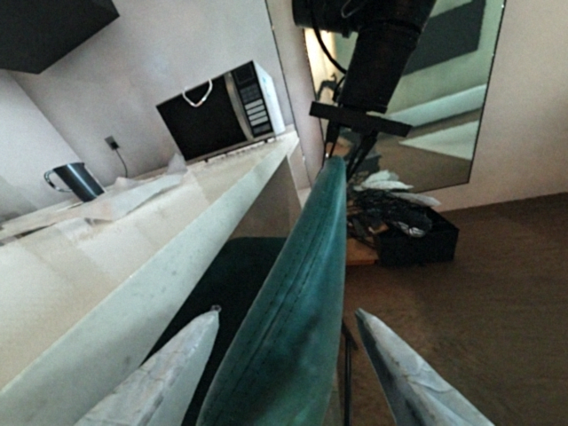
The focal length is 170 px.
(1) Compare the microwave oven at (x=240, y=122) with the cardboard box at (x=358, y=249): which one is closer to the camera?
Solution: microwave oven
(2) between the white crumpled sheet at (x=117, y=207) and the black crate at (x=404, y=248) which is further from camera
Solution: black crate
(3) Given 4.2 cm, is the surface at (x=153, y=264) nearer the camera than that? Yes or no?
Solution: no
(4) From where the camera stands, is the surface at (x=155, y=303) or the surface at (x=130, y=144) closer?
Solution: surface at (x=155, y=303)
